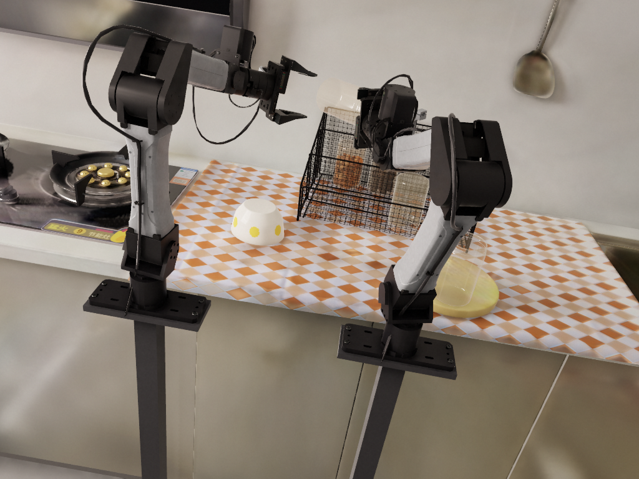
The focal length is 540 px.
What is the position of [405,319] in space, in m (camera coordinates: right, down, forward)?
(0.147, 0.136, 0.912)

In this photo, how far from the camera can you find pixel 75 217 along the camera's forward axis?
47.14 inches

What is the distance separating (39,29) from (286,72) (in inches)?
30.63

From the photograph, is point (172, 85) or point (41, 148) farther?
point (41, 148)

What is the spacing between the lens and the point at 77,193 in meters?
1.214

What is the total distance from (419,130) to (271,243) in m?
0.476

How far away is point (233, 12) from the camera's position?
1.323 metres

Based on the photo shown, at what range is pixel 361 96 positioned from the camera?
1.080 metres

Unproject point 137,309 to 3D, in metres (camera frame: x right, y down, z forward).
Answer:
(-0.322, 0.123, 0.952)

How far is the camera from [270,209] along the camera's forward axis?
1.226m

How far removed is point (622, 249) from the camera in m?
1.470

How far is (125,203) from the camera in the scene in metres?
1.284

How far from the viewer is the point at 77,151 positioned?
4.923ft

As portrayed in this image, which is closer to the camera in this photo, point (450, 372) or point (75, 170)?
point (450, 372)

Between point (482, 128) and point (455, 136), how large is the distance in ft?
0.240

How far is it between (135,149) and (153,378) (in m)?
0.468

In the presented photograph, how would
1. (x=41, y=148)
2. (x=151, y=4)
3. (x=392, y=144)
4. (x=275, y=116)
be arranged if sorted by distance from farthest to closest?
1. (x=41, y=148)
2. (x=151, y=4)
3. (x=275, y=116)
4. (x=392, y=144)
